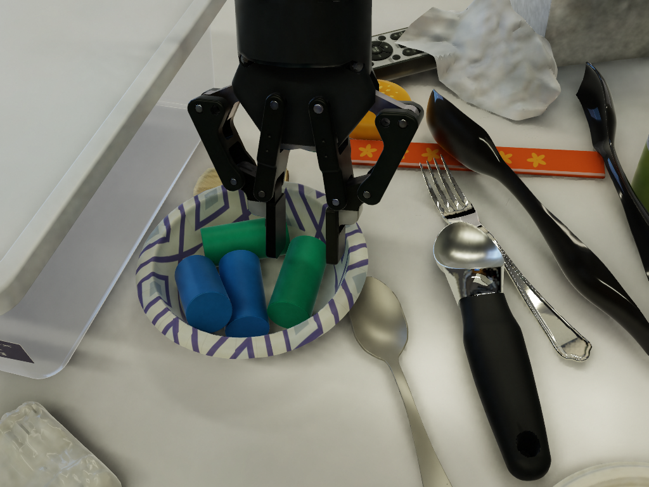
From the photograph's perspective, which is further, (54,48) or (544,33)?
(544,33)

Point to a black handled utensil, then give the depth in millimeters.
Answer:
(514, 428), 396 millimeters

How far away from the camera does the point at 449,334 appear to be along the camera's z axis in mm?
466

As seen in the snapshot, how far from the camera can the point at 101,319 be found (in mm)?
490

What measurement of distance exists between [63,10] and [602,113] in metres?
0.429

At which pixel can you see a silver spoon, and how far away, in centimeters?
[379, 323], 47.1 centimeters

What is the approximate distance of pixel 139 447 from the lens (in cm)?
42.5

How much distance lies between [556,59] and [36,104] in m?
0.440

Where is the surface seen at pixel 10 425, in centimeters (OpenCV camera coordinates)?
(-18.0, 10.4, 41.2)

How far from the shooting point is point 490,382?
41.4 centimetres

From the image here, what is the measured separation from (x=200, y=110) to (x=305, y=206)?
0.382ft

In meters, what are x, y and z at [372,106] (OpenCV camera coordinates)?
(0.027, -0.076, 0.402)

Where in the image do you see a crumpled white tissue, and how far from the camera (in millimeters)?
(512, 88), 601 millimeters

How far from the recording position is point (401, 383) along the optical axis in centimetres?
43.2

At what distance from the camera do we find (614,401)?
1.402 ft

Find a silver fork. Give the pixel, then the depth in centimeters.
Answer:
(559, 329), 46.1 centimeters

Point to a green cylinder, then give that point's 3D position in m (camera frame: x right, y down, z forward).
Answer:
(289,307), at (-0.022, 0.040, 0.449)

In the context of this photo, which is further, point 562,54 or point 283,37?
point 562,54

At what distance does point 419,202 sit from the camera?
1.793ft

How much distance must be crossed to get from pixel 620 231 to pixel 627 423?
154 millimetres

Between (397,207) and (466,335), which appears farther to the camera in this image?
(397,207)

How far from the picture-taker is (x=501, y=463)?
0.406 metres
